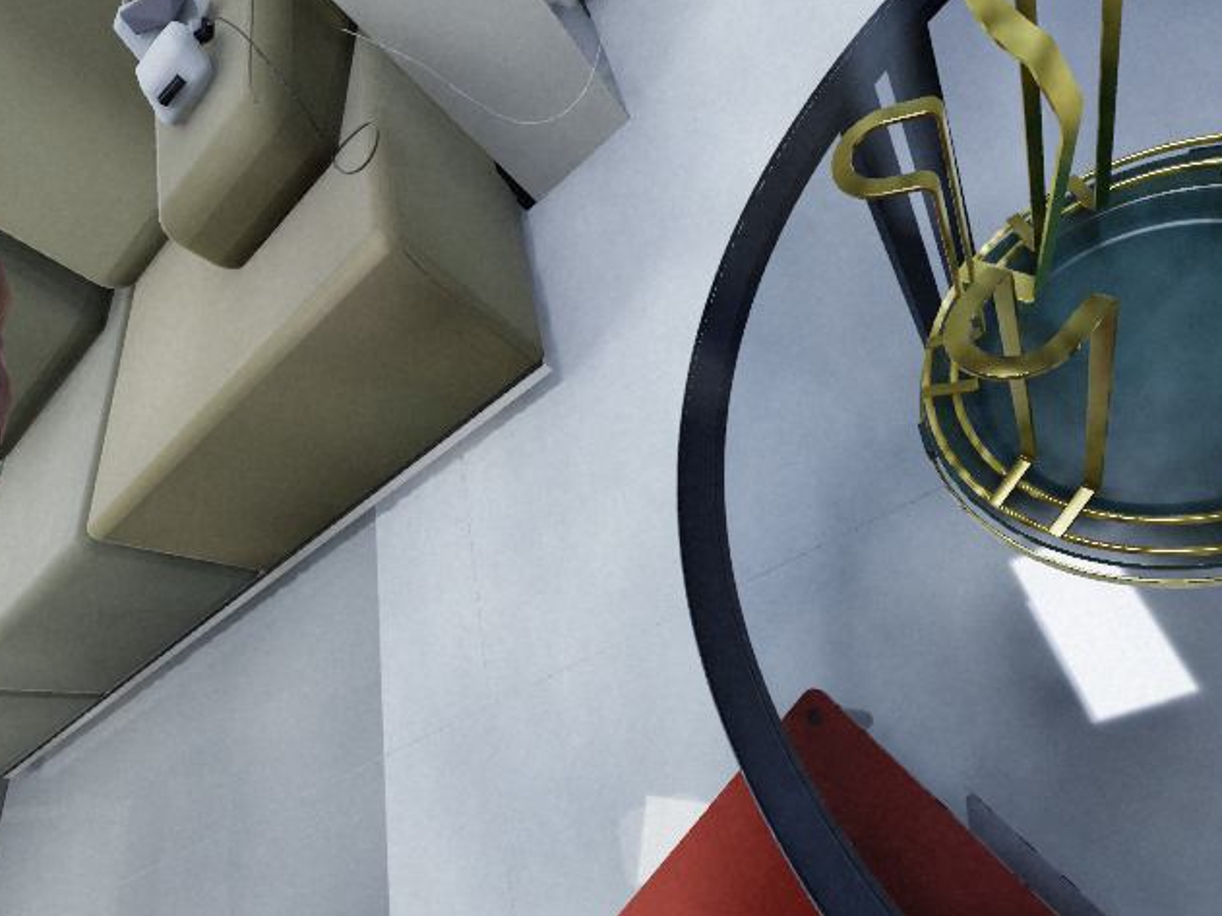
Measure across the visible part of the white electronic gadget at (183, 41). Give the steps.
True size ≈ 13.1 cm
Opposite edges: (139, 62), (214, 27)
Apparent size = √((214 - 139)² + (62 - 27)²) = 83 px
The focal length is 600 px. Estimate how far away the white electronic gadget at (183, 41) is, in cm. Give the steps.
Depth = focal length · true size / apparent size = 600 · 13.1 / 83 = 94.7 cm
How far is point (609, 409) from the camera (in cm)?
109.3
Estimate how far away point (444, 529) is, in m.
1.262
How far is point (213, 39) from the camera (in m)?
1.011
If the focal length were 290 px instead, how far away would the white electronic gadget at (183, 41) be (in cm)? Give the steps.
Depth = focal length · true size / apparent size = 290 · 13.1 / 83 = 45.8 cm
